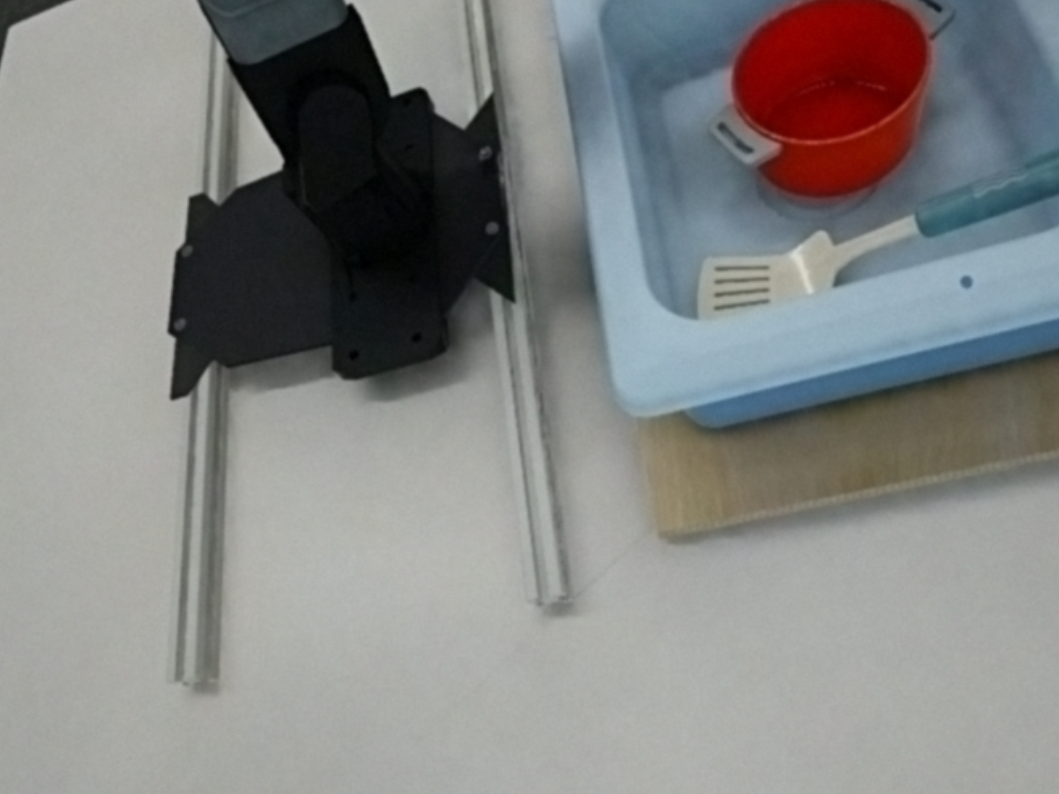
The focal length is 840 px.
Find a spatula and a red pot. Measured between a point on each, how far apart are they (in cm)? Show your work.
Spatula: pixel (806, 273), depth: about 38.8 cm
Red pot: pixel (861, 70), depth: about 42.5 cm
Offset across the image: about 11.8 cm
Depth offset = 42.5 - 38.8 = 3.7 cm
Distance = sqrt(offset across the image^2 + depth offset^2) = sqrt(11.8^2 + 3.7^2) = 12.4 cm
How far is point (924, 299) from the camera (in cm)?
31.0
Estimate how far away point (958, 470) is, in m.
0.372
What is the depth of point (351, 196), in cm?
45.0
